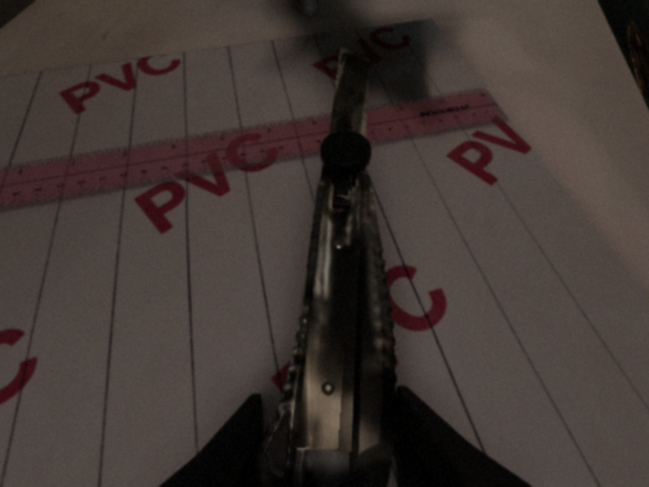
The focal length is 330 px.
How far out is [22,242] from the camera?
0.484 feet

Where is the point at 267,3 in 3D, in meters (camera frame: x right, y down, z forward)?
(-0.046, -0.194, 0.267)

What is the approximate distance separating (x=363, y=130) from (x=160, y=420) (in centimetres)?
15.0

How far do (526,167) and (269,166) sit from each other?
131 millimetres

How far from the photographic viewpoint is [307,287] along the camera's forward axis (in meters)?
0.120

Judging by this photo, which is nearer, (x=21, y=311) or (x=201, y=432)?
(x=201, y=432)

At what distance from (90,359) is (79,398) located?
0.043ft

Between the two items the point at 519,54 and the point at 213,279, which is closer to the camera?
the point at 213,279

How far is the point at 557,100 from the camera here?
203mm

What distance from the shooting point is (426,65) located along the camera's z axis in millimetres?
215

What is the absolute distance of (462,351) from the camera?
0.123m

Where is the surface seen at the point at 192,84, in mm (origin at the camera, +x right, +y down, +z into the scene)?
(-82, -99, 205)

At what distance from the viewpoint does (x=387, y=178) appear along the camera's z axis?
0.544ft

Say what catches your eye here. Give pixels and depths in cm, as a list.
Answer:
- pink plastic ruler [259, 144]: 17.6 cm

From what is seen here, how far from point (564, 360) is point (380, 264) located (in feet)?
0.246

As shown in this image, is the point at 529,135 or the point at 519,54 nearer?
the point at 529,135

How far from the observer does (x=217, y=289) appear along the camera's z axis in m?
0.136

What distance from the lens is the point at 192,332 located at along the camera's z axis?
12.7 centimetres
